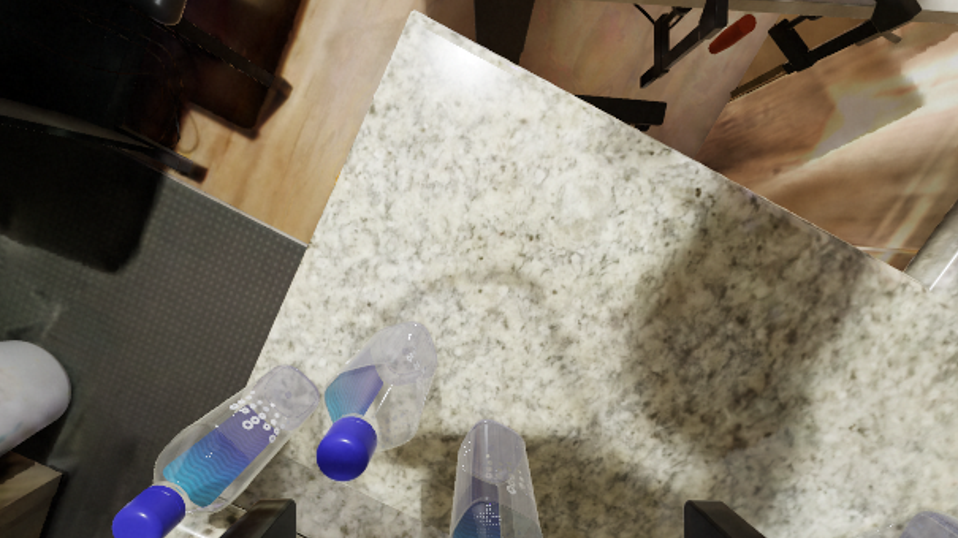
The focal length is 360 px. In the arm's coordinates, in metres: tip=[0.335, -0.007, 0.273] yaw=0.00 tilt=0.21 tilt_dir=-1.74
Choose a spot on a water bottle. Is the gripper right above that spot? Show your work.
Water bottle: at (410, 359)
Where the gripper would land: (484, 289)
Gap right in the image ≈ -0.057 m
Gap up in the image ≈ -0.039 m
Image right, in the arm's axes = (cos(yaw), sin(yaw)) = (cos(0.00), sin(0.00)) = (1.000, 0.000)
Image up, in the arm's axes = (-sin(yaw), cos(yaw)) = (0.000, 1.000)
Move = gap right × image right + gap up × image up = -0.057 × (1.000, 0.000) + (-0.039) × (0.000, 1.000) = (-0.057, -0.039) m
New position = tip + move = (0.335, -0.007) + (-0.057, -0.039) = (0.278, -0.046) m
Distance to move = √((-0.057)² + (-0.039)²) = 0.069 m
Lined up (within 0.02 m)? 0.069 ≥ 0.02, so no
